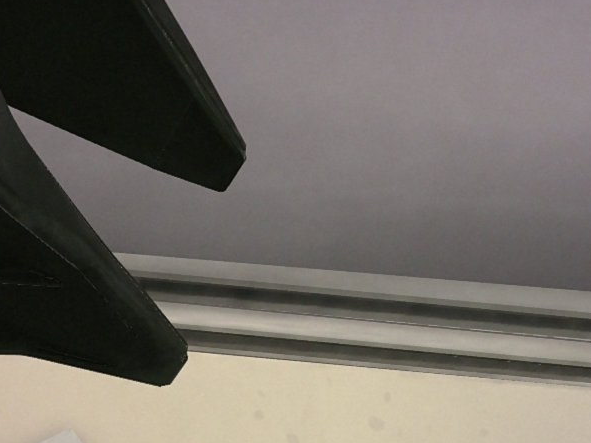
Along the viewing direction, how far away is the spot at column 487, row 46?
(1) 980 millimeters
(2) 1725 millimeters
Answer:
1
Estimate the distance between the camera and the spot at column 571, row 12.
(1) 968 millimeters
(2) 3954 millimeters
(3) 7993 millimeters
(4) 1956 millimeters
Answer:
1
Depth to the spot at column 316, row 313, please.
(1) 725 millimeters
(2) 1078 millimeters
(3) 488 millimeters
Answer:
2
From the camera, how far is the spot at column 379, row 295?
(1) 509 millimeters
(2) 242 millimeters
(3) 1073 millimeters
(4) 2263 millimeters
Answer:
3
